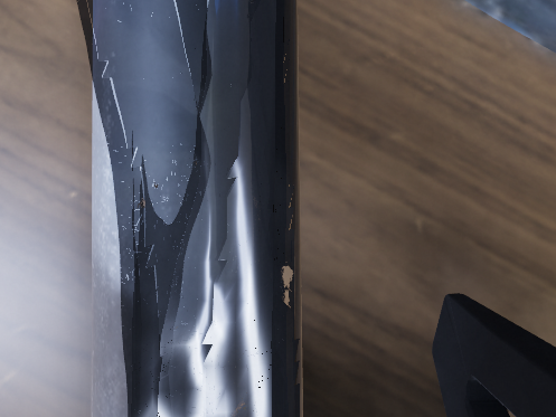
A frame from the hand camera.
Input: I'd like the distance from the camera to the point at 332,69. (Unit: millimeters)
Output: 215
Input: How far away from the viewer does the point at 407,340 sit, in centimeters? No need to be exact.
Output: 21
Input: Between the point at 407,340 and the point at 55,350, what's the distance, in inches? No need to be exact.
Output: 4
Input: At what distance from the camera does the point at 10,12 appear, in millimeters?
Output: 201
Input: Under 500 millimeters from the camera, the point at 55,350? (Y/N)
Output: Y
